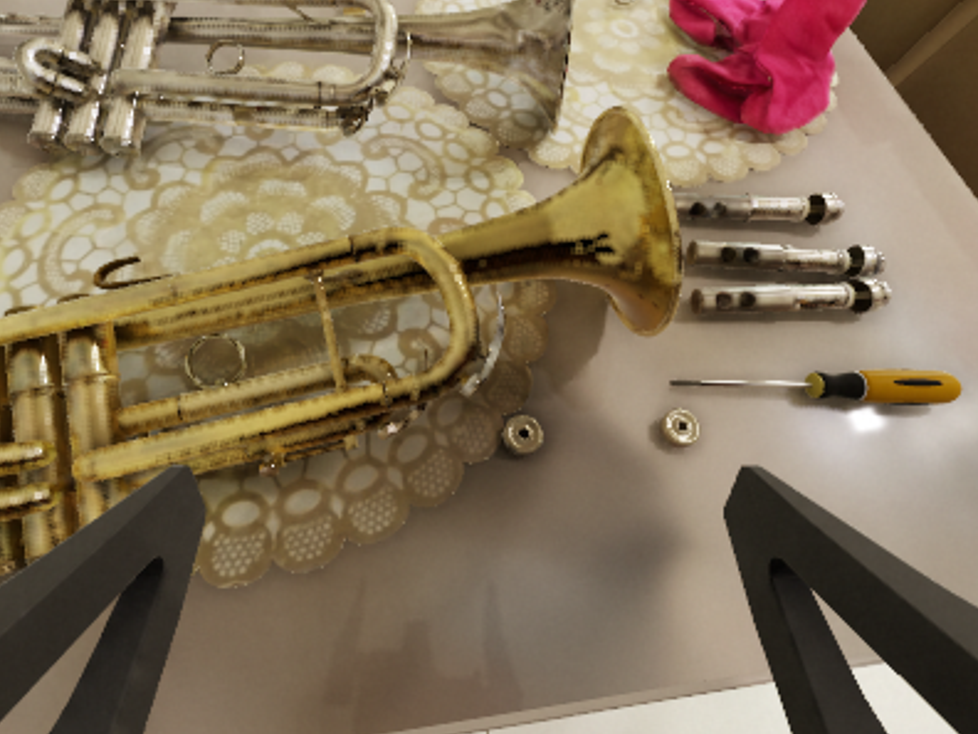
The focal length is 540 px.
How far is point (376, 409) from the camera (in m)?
0.232
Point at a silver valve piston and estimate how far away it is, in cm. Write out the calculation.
Location: (786, 258)
Opposite edges: (686, 256), (886, 262)
Apparent size = sqrt((886 - 686)^2 + (262 - 256)^2) = 200 px
Physical size: about 12.5 cm
Depth = focal length * physical size / apparent size = 540 * 12.5 / 200 = 33.8 cm
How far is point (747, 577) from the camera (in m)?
0.095
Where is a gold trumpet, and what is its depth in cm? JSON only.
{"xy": [40, 458], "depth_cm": 23.4}
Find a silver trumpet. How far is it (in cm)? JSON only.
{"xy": [80, 109], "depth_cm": 35.4}
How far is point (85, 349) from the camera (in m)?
0.245
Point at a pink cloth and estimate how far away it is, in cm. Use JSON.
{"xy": [794, 28], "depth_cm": 40.5}
